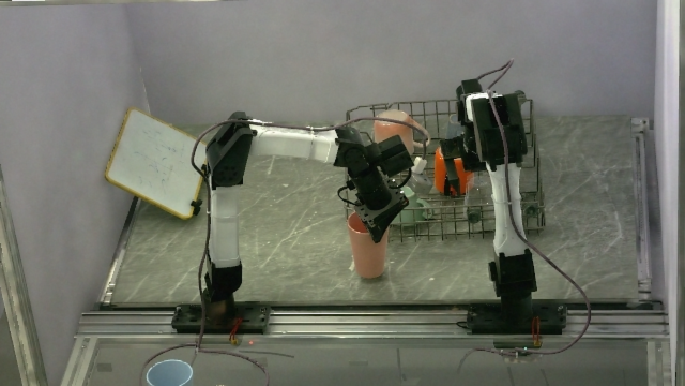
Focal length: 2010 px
(1) distance from camera to the pink cup @ (364, 263)?
Solution: 4.20 m.
(2) If I'm looking through this camera, how far away is the whiteboard @ (146, 169)?
Solution: 4.50 m.
(3) How far does the camera sit from the spot at (532, 251)?
Solution: 4.28 m.
